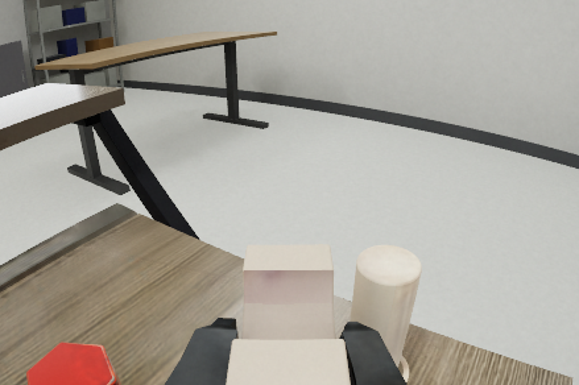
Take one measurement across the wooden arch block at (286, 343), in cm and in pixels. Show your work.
True size: about 2.9 cm
Opposite edges: (232, 343), (345, 343)
Size in pixels = 345 - 232 = 113 px
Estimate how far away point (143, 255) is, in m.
0.332
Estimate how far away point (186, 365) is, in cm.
9.8
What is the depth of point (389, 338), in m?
0.175
